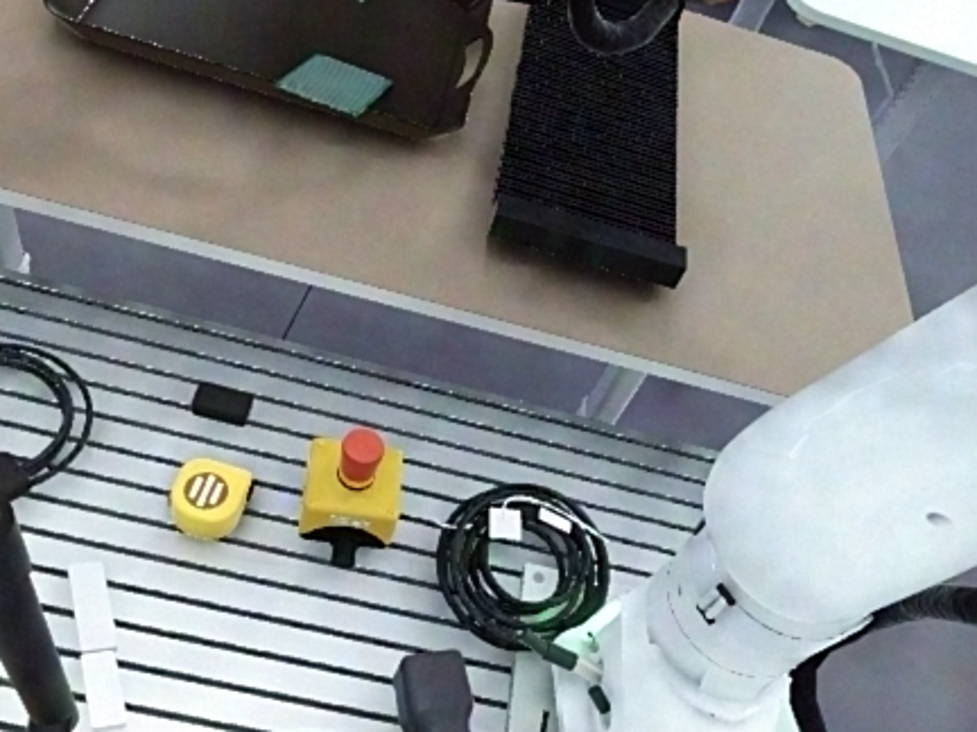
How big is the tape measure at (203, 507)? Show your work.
Actual span ≈ 6.2 cm
Opposite edges: (190, 534), (224, 465)
Span in the image = √((224 − 190)² + (534 − 465)²) = 77 px
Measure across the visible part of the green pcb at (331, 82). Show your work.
Actual span ≈ 8.1 cm
Opposite edges: (294, 69), (374, 98)
Span in the image = √((374 − 294)² + (98 − 69)²) = 85 px
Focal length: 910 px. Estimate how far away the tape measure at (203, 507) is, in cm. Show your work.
Distance from the camera = focal length × actual span ÷ span in the image = 910 × 6.2 ÷ 77 = 73.3 cm
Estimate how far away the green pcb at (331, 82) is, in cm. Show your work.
Distance from the camera = focal length × actual span ÷ span in the image = 910 × 8.1 ÷ 85 = 86.7 cm
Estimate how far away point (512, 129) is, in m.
0.89
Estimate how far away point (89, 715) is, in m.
0.64
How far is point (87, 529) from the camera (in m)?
0.73
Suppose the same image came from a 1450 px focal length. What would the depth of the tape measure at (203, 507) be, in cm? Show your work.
Distance from the camera = focal length × actual span ÷ span in the image = 1450 × 6.2 ÷ 77 = 116.8 cm
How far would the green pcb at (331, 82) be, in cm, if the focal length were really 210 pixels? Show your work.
Distance from the camera = focal length × actual span ÷ span in the image = 210 × 8.1 ÷ 85 = 20.0 cm
